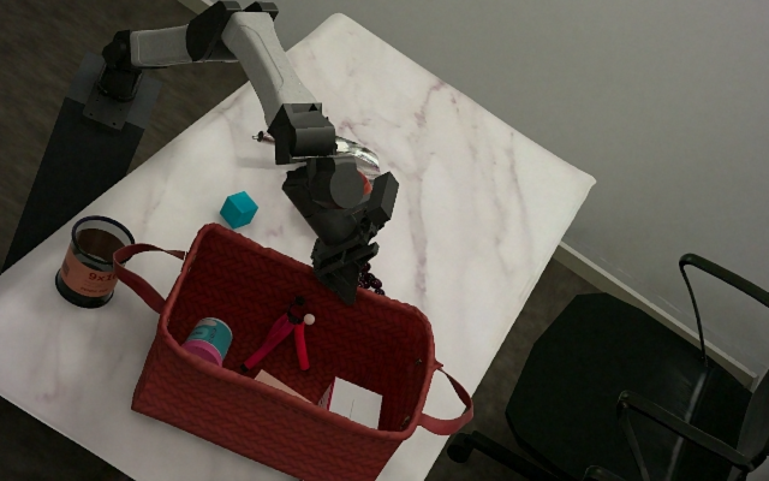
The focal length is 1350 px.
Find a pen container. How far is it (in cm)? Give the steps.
Location: (91, 237)
Edges: (74, 304), (111, 219)
Size in pixels = sqrt((111 - 74)^2 + (304 - 219)^2) = 93 px
True size ≈ 13.2 cm
Distance from the camera = focal length * true size / size in pixels = 1350 * 13.2 / 93 = 191.6 cm
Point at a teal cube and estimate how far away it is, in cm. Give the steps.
Location: (233, 209)
Edges: (226, 220), (250, 199)
Size in pixels = sqrt((250 - 226)^2 + (220 - 199)^2) = 32 px
True size ≈ 5.3 cm
Distance from the camera = focal length * true size / size in pixels = 1350 * 5.3 / 32 = 223.6 cm
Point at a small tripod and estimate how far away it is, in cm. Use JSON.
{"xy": [285, 326], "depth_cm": 195.1}
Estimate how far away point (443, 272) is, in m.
2.328
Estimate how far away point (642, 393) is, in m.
2.801
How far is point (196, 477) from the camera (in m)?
1.803
